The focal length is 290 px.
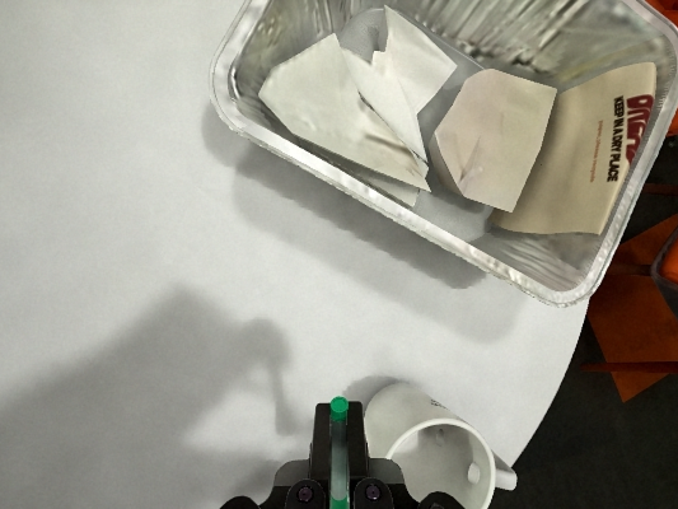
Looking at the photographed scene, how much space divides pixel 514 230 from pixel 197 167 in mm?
312

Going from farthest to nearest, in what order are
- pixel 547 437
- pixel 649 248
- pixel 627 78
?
pixel 649 248
pixel 547 437
pixel 627 78

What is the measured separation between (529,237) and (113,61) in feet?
1.38

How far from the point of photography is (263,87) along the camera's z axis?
21.4cm

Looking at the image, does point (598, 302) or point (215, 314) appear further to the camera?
point (598, 302)

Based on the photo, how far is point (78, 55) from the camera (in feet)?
0.86

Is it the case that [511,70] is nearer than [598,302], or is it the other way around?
[511,70]

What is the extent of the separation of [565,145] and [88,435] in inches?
20.44

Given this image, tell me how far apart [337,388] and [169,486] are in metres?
0.18

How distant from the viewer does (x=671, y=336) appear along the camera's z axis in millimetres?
1272

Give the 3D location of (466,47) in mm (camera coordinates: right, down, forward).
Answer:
(136, -222, 313)

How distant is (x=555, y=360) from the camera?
0.34m

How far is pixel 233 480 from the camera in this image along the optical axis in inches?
11.09

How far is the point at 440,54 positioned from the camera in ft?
0.94

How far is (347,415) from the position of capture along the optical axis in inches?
4.90

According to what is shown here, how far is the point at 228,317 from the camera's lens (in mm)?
282

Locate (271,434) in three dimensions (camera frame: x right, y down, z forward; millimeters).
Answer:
(-67, 177, 287)
